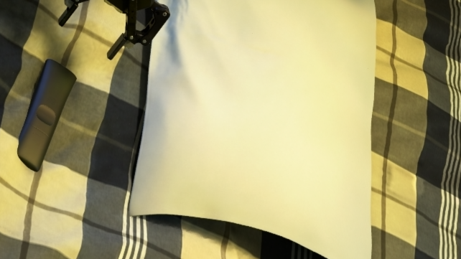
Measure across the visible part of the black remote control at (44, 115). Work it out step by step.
True size ~ 4.6 cm
Edges: (28, 109), (58, 121)
Apparent size = sqrt((58 - 28)**2 + (121 - 109)**2) = 32 px
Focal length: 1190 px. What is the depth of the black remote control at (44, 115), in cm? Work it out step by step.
Depth = focal length * true size / apparent size = 1190 * 4.6 / 32 = 171.1 cm
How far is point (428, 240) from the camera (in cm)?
203.0
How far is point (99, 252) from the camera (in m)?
1.589
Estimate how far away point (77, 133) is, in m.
1.692
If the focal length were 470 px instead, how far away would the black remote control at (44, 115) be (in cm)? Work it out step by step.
Depth = focal length * true size / apparent size = 470 * 4.6 / 32 = 67.6 cm
